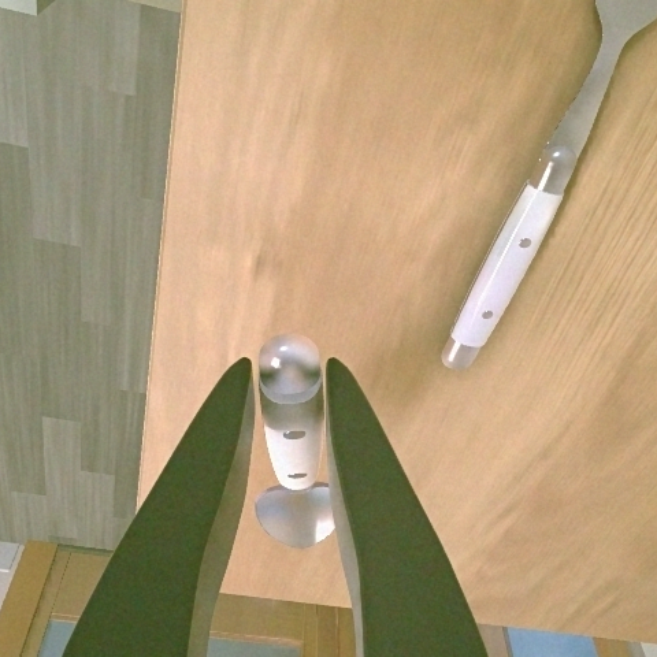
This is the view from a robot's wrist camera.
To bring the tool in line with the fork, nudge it right.
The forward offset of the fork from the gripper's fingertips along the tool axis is 94 mm.
